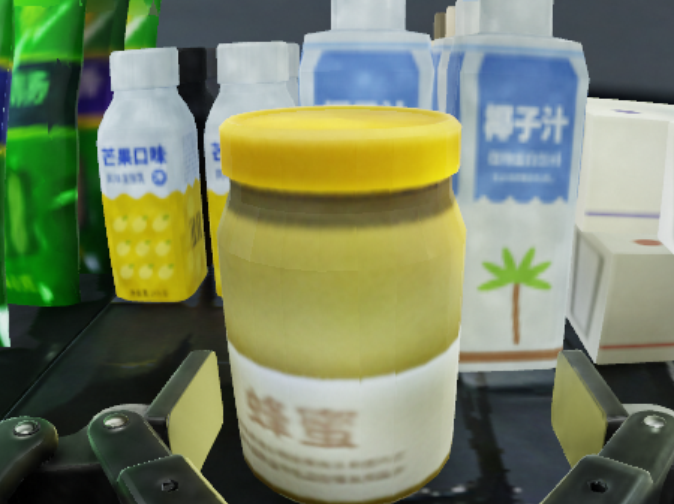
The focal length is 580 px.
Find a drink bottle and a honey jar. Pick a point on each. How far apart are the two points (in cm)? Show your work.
Drink bottle: pixel (164, 225), depth ≈ 27.7 cm
Honey jar: pixel (316, 302), depth ≈ 13.1 cm
Difference across the image ≈ 10.0 cm
Depth difference = 27.7 - 13.1 = 14.6 cm
Total distance = √(difference across the image² + depth difference²) = √(10.0² + 14.6²) = 17.7 cm
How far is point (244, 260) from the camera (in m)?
0.135
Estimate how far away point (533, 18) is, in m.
0.199
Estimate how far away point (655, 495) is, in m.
0.082
